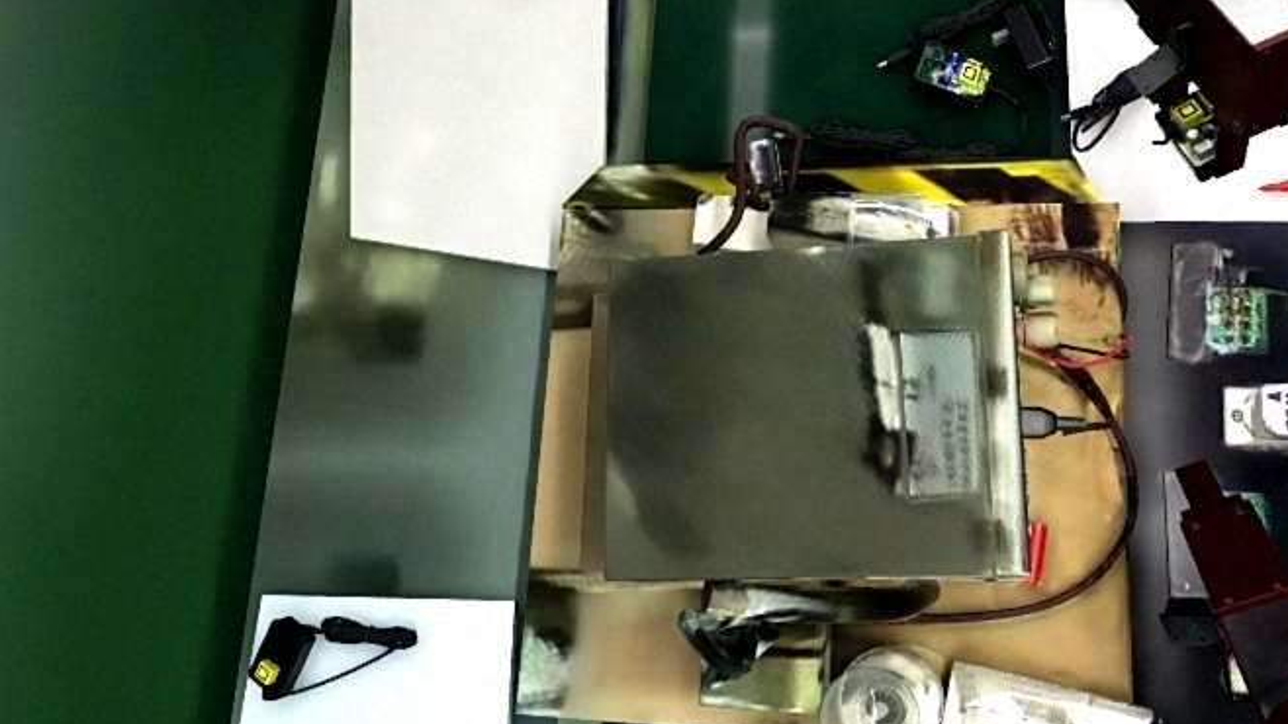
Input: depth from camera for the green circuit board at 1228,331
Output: Approx. 0.943 m
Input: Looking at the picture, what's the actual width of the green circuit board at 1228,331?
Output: Approx. 0.048 m
